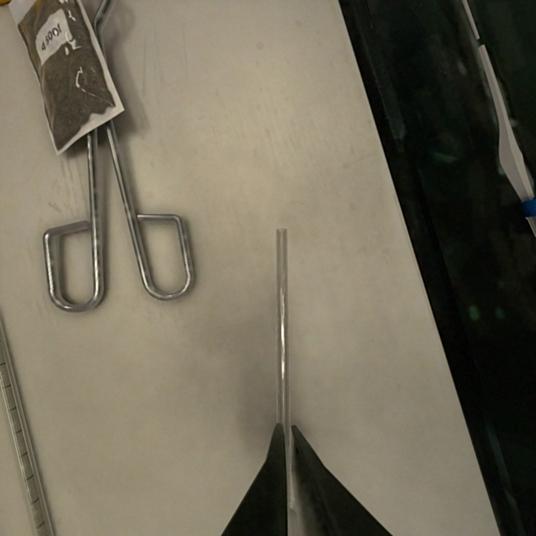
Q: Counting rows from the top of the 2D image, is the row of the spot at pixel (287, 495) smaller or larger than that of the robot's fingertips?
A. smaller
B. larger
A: B
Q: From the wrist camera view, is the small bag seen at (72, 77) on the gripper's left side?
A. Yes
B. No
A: A
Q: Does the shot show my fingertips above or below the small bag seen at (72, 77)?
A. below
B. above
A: A
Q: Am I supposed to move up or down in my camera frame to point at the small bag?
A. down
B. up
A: B
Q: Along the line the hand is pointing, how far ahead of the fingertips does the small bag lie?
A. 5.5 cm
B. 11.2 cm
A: A
